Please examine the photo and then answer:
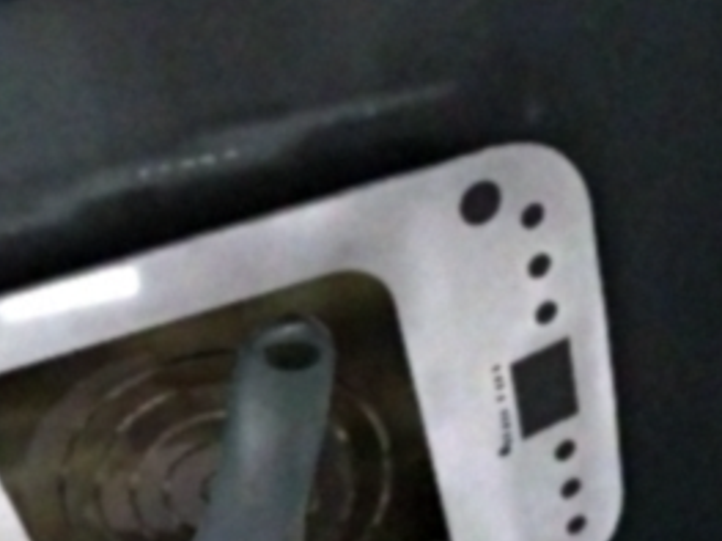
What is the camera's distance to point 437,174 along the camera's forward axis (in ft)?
0.853

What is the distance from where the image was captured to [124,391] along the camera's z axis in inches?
10.58

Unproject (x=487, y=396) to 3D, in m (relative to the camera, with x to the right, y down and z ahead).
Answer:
(0.032, 0.034, 0.294)

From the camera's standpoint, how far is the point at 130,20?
259mm

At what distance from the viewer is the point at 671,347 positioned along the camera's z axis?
33.8 centimetres

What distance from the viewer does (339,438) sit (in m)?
0.289

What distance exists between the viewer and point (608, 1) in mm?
283

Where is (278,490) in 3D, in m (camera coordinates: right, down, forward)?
(-0.016, 0.043, 0.209)

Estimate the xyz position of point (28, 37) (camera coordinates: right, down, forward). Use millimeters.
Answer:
(-80, -56, 256)

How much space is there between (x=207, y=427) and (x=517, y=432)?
86 millimetres

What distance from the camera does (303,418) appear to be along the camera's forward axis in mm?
202

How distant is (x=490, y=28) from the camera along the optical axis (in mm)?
280

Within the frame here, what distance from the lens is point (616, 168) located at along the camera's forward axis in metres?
0.306
